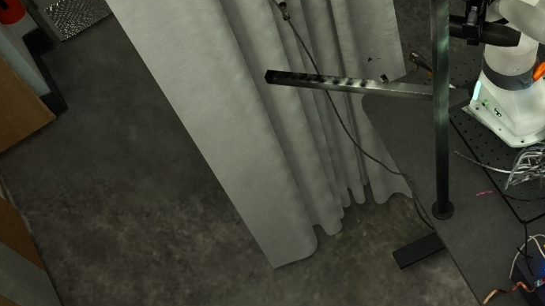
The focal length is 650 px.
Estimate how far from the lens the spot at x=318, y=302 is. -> 2.39 m
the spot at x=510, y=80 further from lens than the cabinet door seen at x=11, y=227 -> no
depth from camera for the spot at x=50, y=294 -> 2.44 m
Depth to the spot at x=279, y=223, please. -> 2.21 m
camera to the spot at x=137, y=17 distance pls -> 1.37 m
